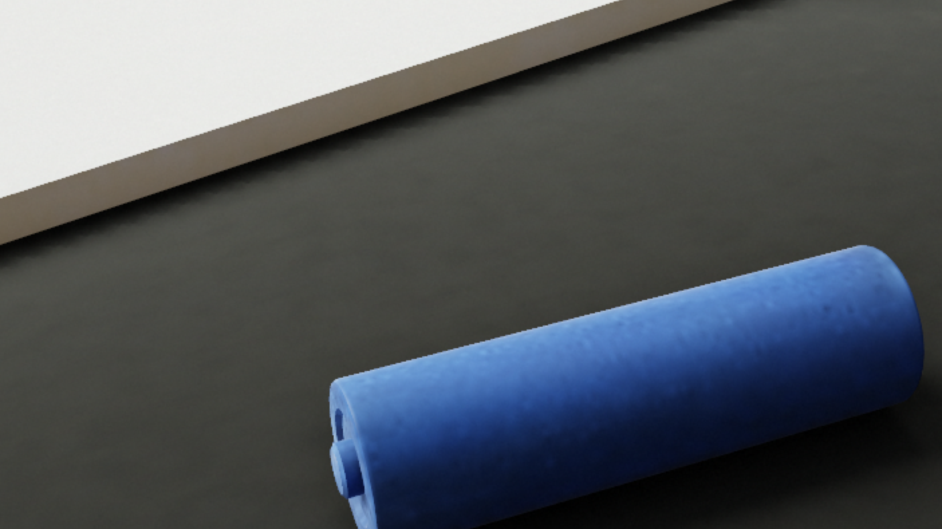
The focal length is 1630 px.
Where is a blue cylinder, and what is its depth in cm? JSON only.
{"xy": [460, 461], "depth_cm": 12.7}
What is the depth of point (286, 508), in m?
0.141
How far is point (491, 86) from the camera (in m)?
0.226
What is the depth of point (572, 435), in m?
0.130
